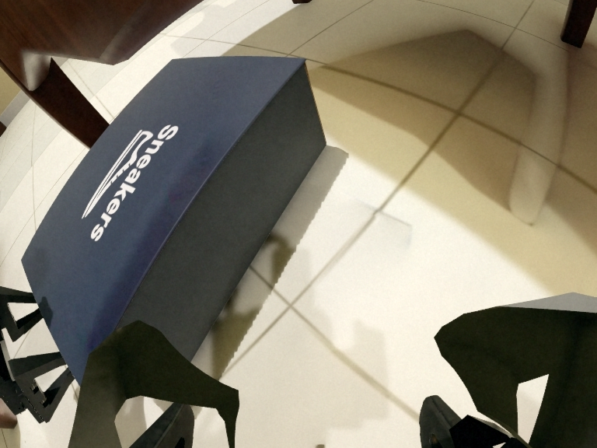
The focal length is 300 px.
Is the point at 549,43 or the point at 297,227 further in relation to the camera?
the point at 549,43

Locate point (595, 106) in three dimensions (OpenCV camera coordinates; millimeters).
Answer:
(424, -168, 254)

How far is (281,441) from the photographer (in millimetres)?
205

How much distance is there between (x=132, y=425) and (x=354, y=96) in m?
0.476

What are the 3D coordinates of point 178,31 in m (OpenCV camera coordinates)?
(-0.368, -0.590, 0.741)

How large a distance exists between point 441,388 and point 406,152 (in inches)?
9.22

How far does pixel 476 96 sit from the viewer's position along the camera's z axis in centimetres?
31.5

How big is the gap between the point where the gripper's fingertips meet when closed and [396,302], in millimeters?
158

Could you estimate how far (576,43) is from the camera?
1.006 feet

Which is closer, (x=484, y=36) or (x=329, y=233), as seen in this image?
(x=329, y=233)

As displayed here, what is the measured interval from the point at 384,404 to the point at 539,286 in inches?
6.61

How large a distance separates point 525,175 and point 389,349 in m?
0.226

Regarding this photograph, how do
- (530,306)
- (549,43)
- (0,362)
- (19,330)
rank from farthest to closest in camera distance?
(549,43) > (19,330) > (0,362) > (530,306)

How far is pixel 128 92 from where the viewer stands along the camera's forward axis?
611 mm

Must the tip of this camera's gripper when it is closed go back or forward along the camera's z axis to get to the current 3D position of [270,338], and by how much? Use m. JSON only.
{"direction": "forward", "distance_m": 0.152}

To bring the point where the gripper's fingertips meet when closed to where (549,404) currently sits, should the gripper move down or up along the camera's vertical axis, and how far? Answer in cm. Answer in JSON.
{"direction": "up", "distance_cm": 5.9}

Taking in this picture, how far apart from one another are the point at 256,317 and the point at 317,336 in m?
0.059

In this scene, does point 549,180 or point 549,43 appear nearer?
point 549,180

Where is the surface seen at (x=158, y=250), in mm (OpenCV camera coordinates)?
(-92, 18, 183)

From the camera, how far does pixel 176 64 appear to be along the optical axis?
32.2 centimetres

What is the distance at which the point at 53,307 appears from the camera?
0.192 m

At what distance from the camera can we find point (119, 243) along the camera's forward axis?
0.198 metres

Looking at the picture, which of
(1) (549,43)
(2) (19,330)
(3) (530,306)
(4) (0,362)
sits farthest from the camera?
(1) (549,43)

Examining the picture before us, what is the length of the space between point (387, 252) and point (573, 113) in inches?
13.09

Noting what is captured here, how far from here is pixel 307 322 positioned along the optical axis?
0.250 meters

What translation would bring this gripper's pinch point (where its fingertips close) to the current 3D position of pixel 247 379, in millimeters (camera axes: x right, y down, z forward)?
(-49, 64, 139)

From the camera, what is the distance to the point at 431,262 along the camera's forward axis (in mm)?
244
